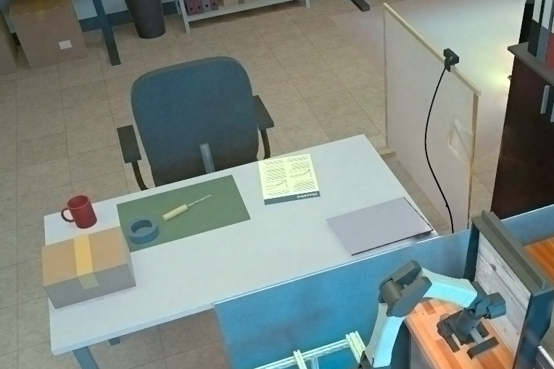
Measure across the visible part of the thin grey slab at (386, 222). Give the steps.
Real size: about 30.3 cm
Endpoints: (338, 237), (419, 213)
Apparent size = sqrt((419 - 338)^2 + (237 - 213)^2) = 84 px
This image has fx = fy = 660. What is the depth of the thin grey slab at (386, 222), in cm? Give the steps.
Distance = focal length * real size / apparent size = 660 * 30.3 / 84 = 238.1 cm
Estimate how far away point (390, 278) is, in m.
1.685
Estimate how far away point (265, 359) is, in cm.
227.7
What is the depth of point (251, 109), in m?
2.633
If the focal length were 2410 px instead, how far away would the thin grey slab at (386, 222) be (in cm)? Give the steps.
Distance = focal length * real size / apparent size = 2410 * 30.3 / 84 = 869.3 cm
